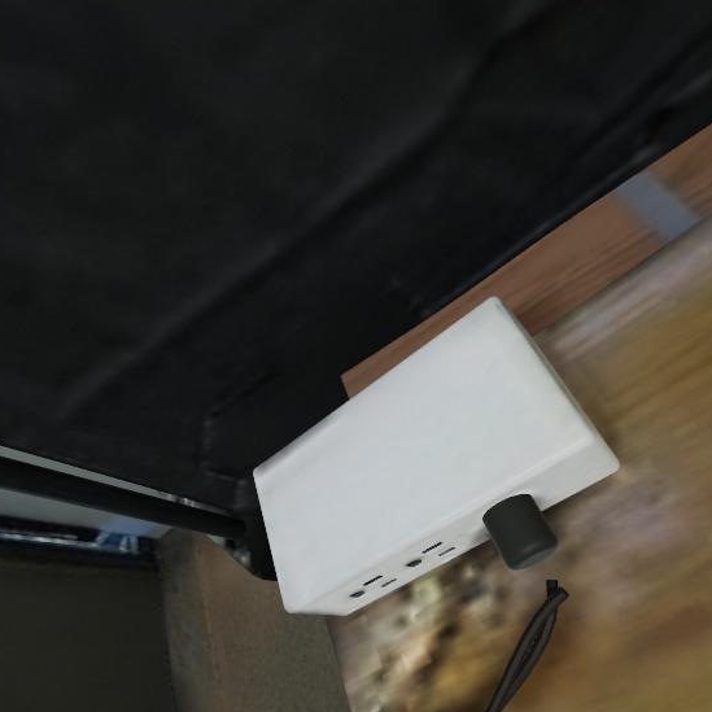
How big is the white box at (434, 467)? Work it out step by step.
Real span ≈ 13.8 cm
Opposite edges: (277, 578), (561, 378)
Apparent span = √((561 - 277)² + (578 - 378)²) = 347 px
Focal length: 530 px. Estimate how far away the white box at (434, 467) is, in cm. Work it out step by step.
Distance from the camera = focal length · real span / apparent span = 530 · 13.8 / 347 = 21.1 cm
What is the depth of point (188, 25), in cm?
18.3
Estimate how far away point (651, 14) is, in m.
0.220
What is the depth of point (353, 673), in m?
0.244
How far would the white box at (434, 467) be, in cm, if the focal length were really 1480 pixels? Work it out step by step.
Distance from the camera = focal length · real span / apparent span = 1480 · 13.8 / 347 = 58.9 cm
